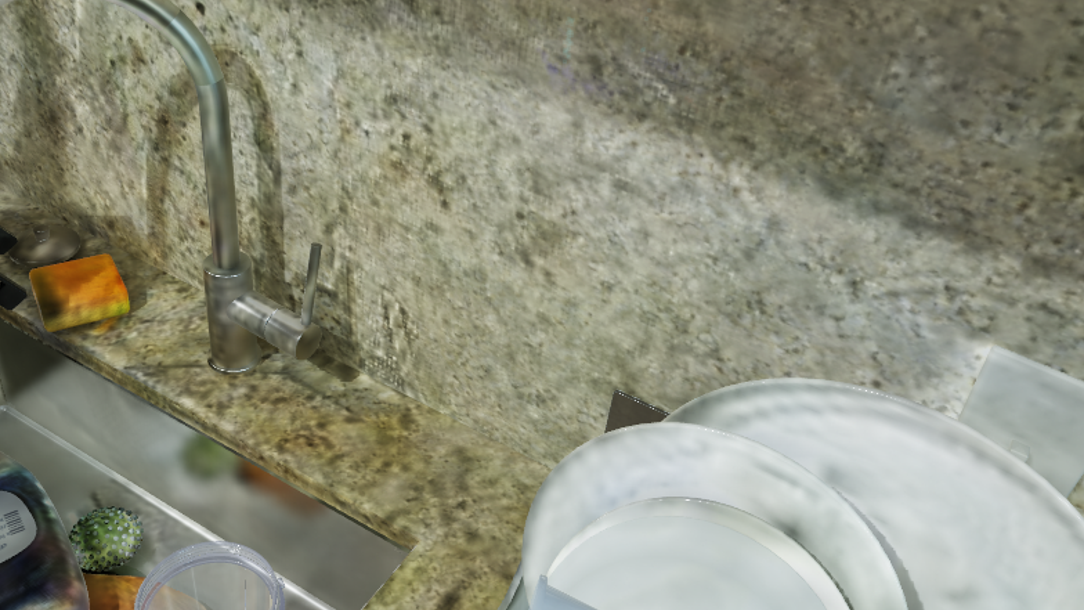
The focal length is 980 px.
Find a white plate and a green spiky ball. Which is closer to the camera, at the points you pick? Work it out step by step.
White plate: pixel (795, 556), depth ≈ 51.0 cm
Green spiky ball: pixel (111, 547), depth ≈ 86.3 cm
Compare the depths: 51.0 < 86.3
Answer: white plate
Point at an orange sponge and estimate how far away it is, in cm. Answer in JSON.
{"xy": [64, 302], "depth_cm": 89.7}
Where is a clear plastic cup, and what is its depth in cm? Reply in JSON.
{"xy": [201, 596], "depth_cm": 74.8}
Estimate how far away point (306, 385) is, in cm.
87.4
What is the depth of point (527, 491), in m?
0.793
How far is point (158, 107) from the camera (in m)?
0.874
